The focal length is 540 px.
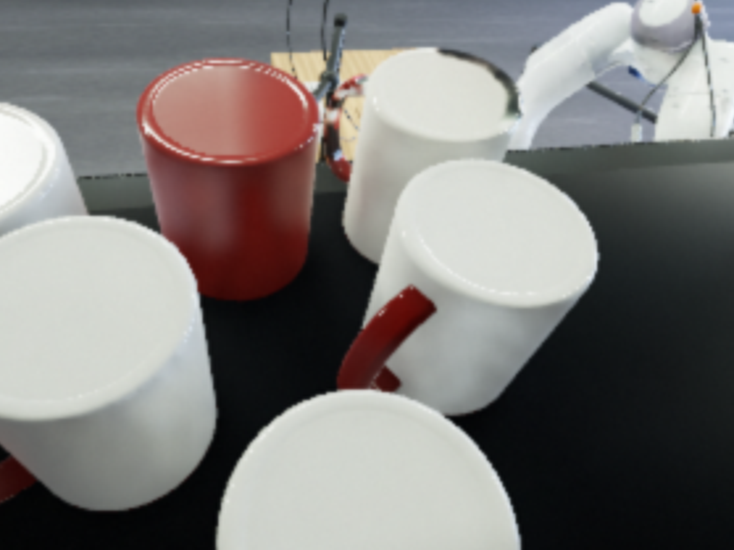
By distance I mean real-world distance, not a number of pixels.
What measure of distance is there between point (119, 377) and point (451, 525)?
0.104 metres

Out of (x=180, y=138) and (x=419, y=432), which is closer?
(x=419, y=432)

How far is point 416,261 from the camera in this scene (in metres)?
0.203

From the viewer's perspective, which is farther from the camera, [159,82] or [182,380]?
[159,82]

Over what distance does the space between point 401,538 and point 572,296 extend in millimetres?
110

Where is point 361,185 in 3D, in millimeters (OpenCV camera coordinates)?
(-4, -48, 292)

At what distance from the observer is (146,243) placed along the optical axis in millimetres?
186

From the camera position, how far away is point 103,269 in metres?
0.177

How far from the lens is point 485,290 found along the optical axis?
197 millimetres

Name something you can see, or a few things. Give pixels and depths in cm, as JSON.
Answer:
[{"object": "red mug", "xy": [232, 232], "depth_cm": 24.6}]

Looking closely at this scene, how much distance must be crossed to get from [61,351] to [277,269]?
5.34 inches

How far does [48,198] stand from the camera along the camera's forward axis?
0.645 ft

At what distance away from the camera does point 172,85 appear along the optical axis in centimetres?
24.5

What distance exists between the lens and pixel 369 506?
0.144 metres

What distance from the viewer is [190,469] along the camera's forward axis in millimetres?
225

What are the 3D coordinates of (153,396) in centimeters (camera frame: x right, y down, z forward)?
(-6.7, 3.8, 16.0)

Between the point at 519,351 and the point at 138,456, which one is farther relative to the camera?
the point at 519,351

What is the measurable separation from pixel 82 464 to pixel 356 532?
0.315 feet
